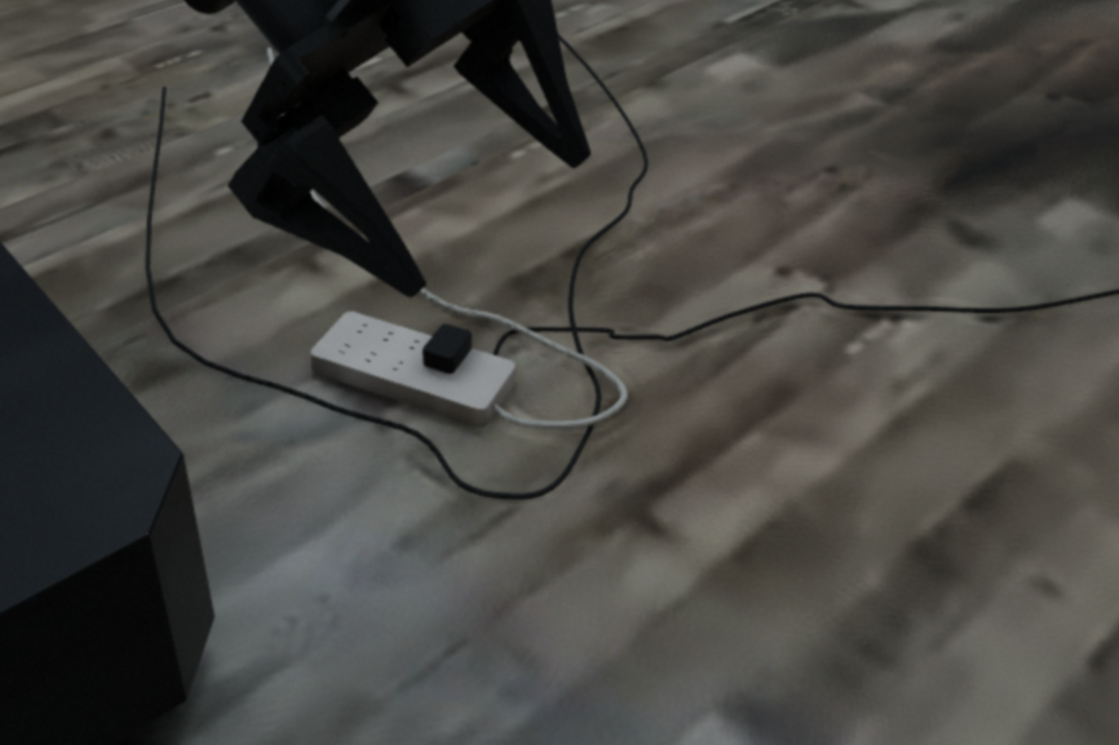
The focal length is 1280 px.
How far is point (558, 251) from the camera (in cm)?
170.4
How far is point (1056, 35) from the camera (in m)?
2.247
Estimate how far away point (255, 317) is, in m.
1.587
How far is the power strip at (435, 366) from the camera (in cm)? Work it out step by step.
Real size ≈ 23.2 cm
Edge pixels: (329, 330), (510, 391)
Size in pixels = sqrt((510 - 329)^2 + (391 - 330)^2) = 191 px
Distance from the camera = focal length * real size / size in pixels = 1280 * 23.2 / 191 = 155.5 cm
